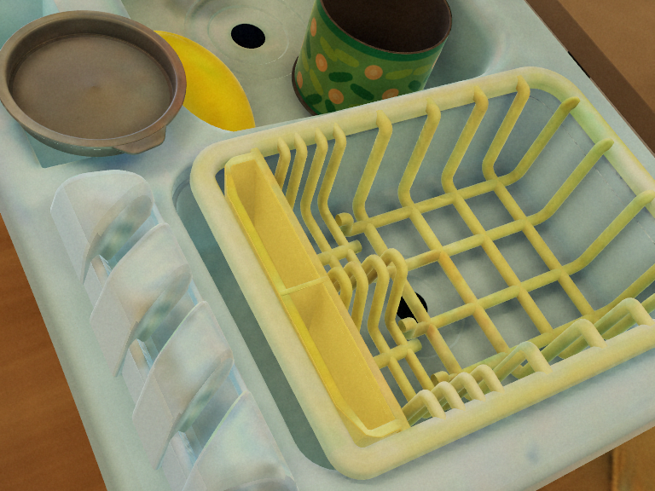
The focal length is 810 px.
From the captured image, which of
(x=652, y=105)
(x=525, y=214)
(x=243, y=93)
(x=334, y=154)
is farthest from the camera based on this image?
(x=652, y=105)

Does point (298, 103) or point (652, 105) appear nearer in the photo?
point (298, 103)

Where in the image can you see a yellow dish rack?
(319, 347)

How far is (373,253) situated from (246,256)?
100mm

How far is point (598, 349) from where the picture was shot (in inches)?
11.03

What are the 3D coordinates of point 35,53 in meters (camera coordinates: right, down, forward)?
(-0.107, -0.071, 0.298)

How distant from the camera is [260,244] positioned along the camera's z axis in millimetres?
272

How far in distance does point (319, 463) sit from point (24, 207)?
137 mm

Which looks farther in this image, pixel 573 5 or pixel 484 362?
pixel 573 5

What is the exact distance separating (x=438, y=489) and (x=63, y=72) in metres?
0.195

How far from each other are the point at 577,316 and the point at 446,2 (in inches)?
6.21

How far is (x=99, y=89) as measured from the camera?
0.964 ft

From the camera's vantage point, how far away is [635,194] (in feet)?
1.101

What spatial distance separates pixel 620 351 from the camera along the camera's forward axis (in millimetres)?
282

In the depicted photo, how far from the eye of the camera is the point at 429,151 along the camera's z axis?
14.45 inches

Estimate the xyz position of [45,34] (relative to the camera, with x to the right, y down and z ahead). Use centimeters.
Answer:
(-10.4, -7.8, 30.0)

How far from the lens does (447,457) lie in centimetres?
25.3

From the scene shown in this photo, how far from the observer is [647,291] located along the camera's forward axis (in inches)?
13.52
